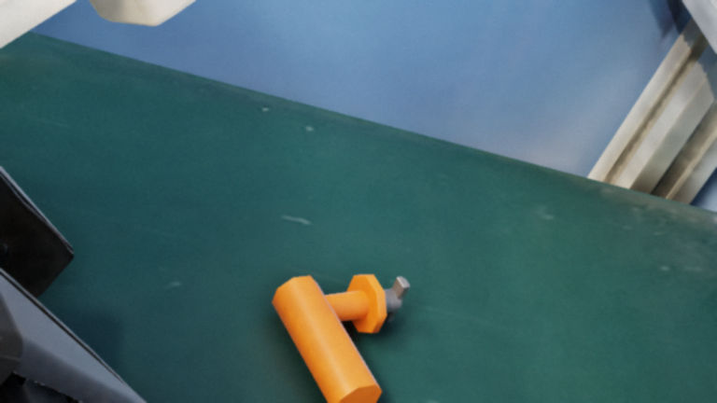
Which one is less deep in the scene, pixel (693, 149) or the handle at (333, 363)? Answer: the handle at (333, 363)
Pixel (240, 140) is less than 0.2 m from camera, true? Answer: no
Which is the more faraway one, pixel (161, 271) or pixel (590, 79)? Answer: pixel (590, 79)
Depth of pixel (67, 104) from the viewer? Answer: around 0.36 m
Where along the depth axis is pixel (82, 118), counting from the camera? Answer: around 0.35 m
